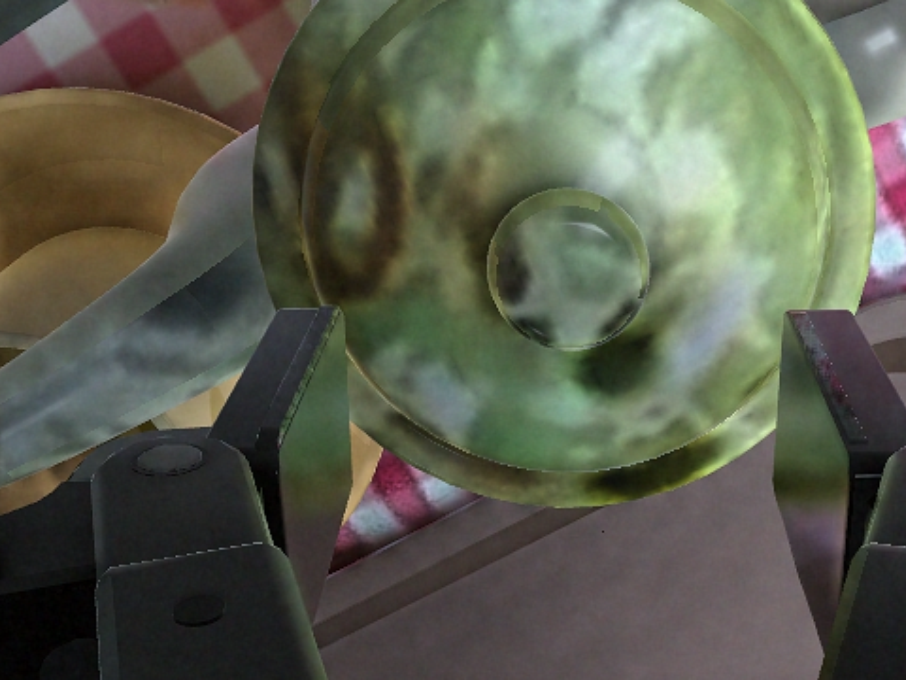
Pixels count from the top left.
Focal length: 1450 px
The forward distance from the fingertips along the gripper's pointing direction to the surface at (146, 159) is 23.3 centimeters.
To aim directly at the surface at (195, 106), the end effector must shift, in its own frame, down.
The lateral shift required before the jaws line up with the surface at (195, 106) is 9.9 centimeters to the left.
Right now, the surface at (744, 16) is 7.8 centimeters from the gripper tips.
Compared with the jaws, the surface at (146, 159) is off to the left.
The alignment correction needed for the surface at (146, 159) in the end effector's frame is 10.9 centimeters to the left and 3.1 centimeters down.
